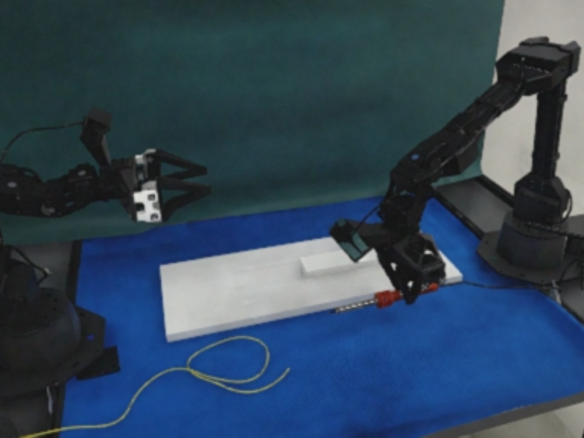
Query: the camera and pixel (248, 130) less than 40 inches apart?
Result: no
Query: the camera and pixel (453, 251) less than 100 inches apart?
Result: yes
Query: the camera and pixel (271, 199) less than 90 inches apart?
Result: yes
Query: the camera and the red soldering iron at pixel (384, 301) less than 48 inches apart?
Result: yes
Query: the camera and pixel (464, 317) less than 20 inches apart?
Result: no
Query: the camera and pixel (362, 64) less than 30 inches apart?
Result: no
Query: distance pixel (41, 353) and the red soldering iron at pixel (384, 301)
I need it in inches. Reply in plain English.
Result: The distance separating pixel (41, 353) and the red soldering iron at pixel (384, 301) is roughly 20.8 inches.
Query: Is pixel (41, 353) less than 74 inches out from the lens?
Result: yes
